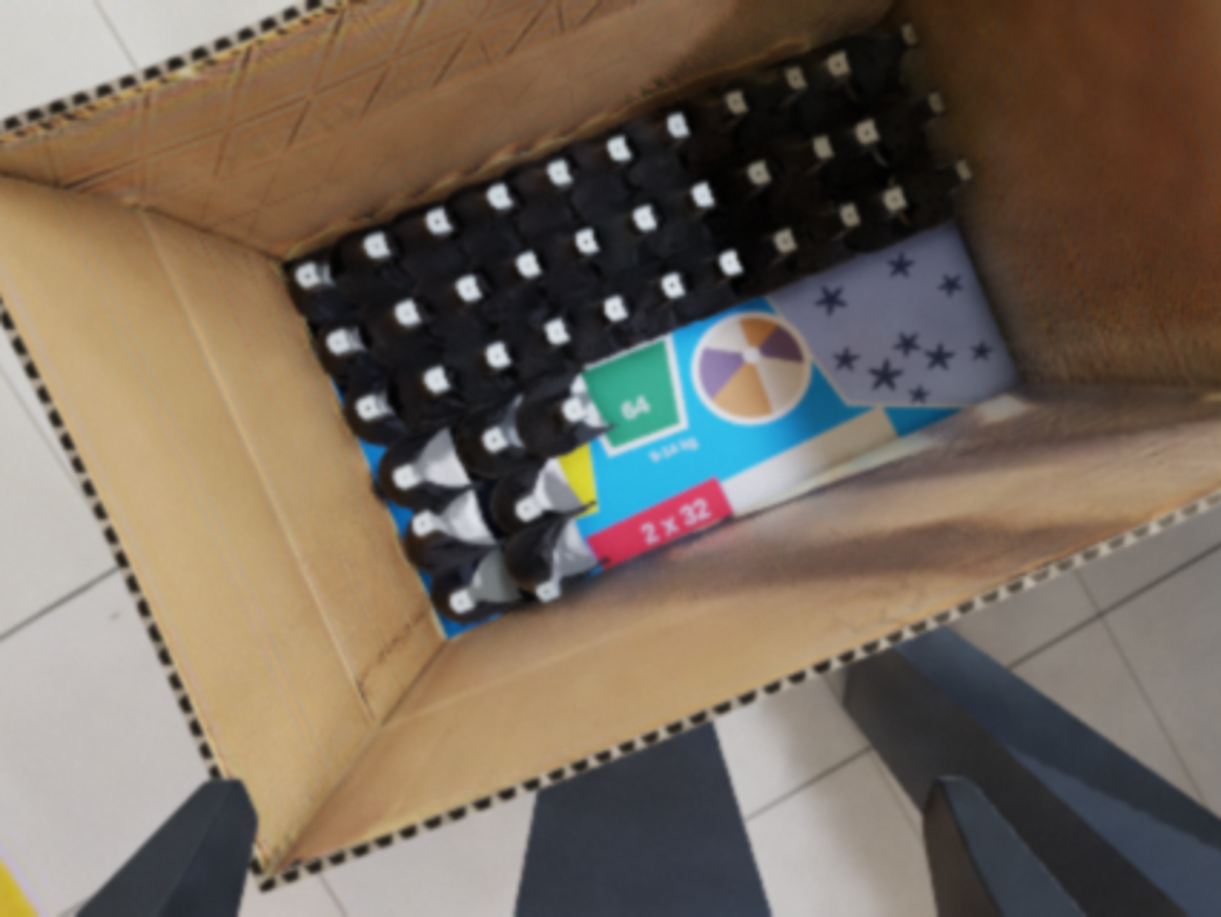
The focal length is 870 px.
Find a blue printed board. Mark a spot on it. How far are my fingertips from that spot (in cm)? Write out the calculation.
Where the fingertips would meet: at (589, 799), depth ≈ 11.2 cm
Blue printed board: at (715, 385), depth ≈ 59.2 cm
Forward = object depth - fingertip depth = 59.2 - 11.2 = 48.0 cm
Right of the fingertips ≈ 6.1 cm
Down from the fingertips ≈ -9.4 cm
Straight-line distance = √(forward² + right² + down²) = √(48.0² + 6.1² + (-9.4)²) = 49.3 cm
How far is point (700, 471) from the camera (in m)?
0.60
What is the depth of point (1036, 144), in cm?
47.0
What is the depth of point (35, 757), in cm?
128.3
